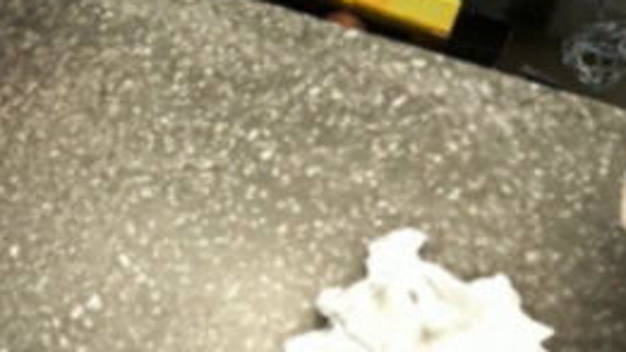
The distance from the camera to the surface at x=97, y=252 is 32 centimetres.
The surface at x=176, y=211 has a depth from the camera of 33 centimetres.
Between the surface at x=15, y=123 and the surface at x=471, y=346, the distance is 20 centimetres.
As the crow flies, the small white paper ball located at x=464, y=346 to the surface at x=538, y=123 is 10 centimetres.
